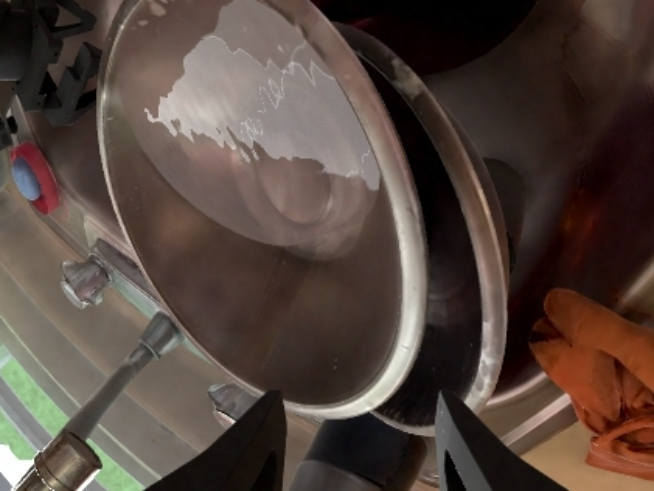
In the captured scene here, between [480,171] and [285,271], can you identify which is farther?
[285,271]

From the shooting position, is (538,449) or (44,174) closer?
(538,449)

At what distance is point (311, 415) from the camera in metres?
0.260

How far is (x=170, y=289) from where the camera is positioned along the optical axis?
0.340 meters

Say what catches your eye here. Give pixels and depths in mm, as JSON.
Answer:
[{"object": "large steel bowl", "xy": [291, 243], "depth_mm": 320}]

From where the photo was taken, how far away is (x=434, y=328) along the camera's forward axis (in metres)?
0.291

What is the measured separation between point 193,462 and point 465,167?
12.5 centimetres

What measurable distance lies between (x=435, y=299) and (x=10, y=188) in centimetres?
62.1

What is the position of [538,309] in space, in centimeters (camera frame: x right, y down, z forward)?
(15.1, 4.8, 28.6)

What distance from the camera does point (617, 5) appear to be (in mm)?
203

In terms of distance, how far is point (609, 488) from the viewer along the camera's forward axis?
263mm

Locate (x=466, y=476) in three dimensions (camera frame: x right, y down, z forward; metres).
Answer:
(0.025, 0.043, 0.070)

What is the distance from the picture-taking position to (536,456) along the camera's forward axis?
0.911 feet

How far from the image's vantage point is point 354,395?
22.1 cm

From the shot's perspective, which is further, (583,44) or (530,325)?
(530,325)

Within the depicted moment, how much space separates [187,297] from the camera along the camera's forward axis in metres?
0.341

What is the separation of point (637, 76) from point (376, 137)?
8.27 inches
